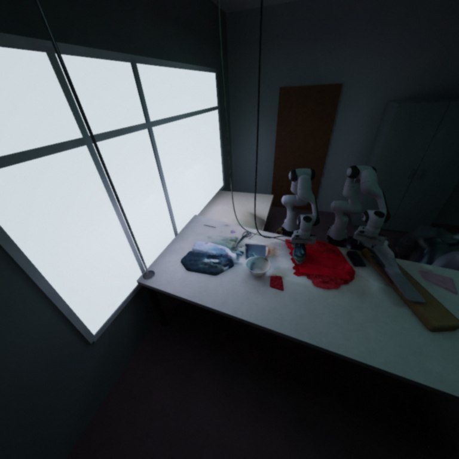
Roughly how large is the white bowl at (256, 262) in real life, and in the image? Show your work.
Actual span ≈ 16.7 cm
Edges: (251, 257), (265, 271)
Apparent span = sqrt((265 - 251)^2 + (271 - 257)^2) = 20 px
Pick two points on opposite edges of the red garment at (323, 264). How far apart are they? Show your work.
Actual span ≈ 49.0 cm
Edges: (292, 266), (348, 263)
Apparent span = sqrt((348 - 292)^2 + (266 - 263)^2) = 56 px
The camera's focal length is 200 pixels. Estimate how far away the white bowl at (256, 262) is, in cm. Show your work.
Distance from the camera = focal length * actual span / apparent span = 200 * 16.7 / 20 = 167.0 cm
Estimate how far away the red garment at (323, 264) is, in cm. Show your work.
Distance from the camera = focal length * actual span / apparent span = 200 * 49.0 / 56 = 175.0 cm
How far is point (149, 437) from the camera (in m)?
1.442
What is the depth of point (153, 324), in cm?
215.1
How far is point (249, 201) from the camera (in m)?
3.025
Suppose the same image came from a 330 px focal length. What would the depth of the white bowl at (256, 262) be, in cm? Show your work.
Distance from the camera = focal length * actual span / apparent span = 330 * 16.7 / 20 = 275.6 cm
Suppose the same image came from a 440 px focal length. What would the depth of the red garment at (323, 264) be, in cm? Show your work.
Distance from the camera = focal length * actual span / apparent span = 440 * 49.0 / 56 = 385.0 cm
